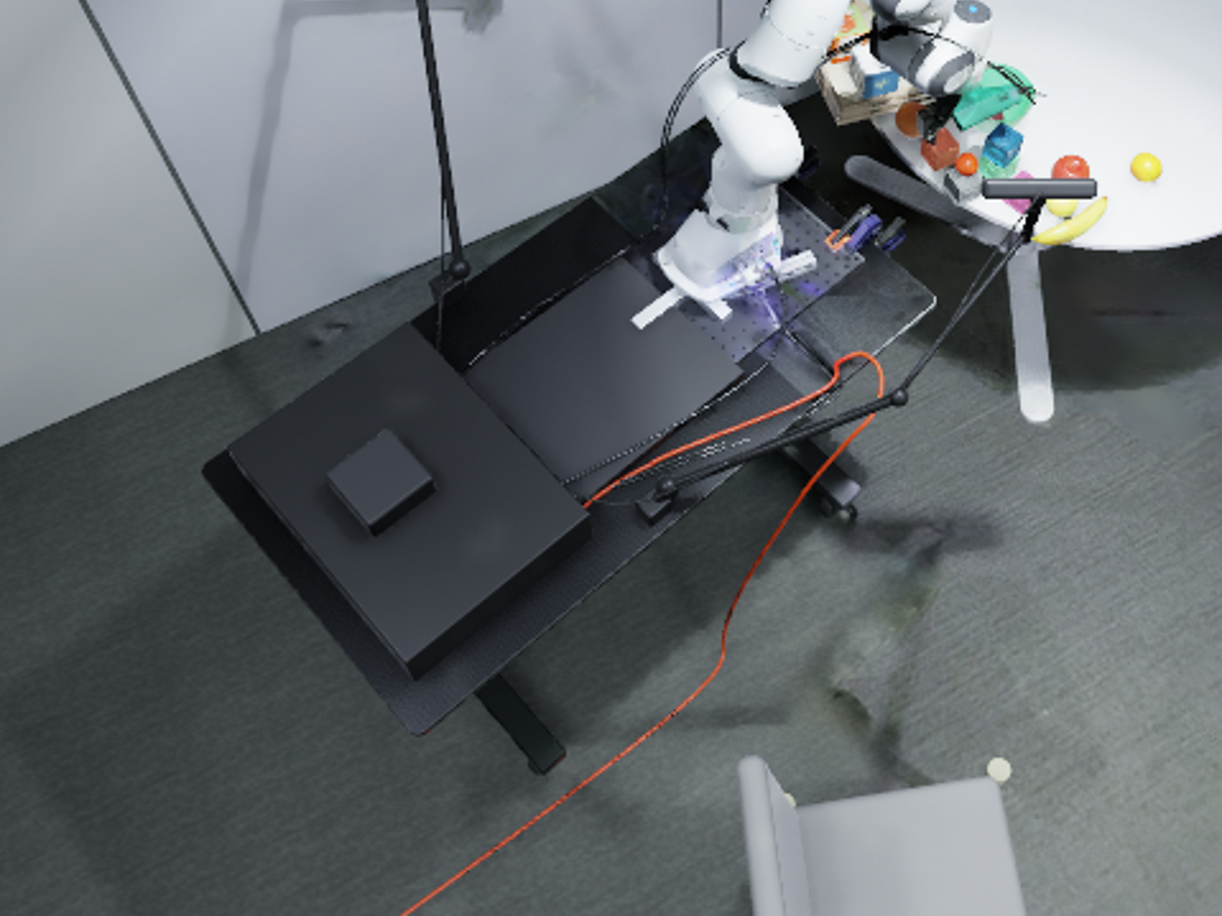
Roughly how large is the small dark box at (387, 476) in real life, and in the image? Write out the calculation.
Physical size ~ 12.4 cm
Endpoints: (347, 507), (415, 456)
Apparent size = sqrt((415 - 347)**2 + (507 - 456)**2) = 85 px
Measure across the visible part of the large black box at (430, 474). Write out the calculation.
Physical size ~ 35.3 cm
Endpoints: (320, 566), (499, 418)
Apparent size = sqrt((499 - 320)**2 + (566 - 418)**2) = 232 px
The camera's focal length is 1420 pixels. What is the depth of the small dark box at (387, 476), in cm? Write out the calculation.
Distance = focal length * physical size / apparent size = 1420 * 12.4 / 85 = 207.2 cm
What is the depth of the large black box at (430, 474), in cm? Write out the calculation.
Distance = focal length * physical size / apparent size = 1420 * 35.3 / 232 = 216.1 cm
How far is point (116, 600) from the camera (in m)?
3.022
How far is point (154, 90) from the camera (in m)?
2.649
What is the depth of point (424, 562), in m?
2.161
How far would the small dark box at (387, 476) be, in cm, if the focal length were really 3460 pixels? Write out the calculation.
Distance = focal length * physical size / apparent size = 3460 * 12.4 / 85 = 504.8 cm
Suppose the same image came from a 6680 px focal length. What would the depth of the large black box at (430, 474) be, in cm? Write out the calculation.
Distance = focal length * physical size / apparent size = 6680 * 35.3 / 232 = 1016.4 cm
